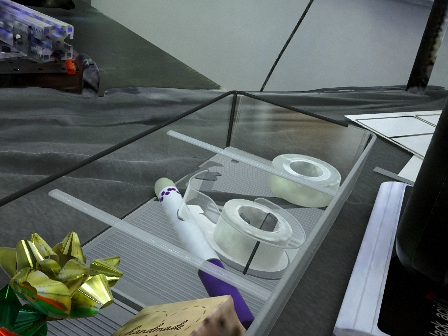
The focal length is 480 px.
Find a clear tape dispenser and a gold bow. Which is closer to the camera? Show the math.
Clear tape dispenser: pixel (274, 239), depth ~ 26.5 cm
Gold bow: pixel (33, 270), depth ~ 18.5 cm
Comparison: 18.5 < 26.5
Closer: gold bow
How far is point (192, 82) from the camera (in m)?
0.605
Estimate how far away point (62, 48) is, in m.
0.551
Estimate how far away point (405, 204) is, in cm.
35.5
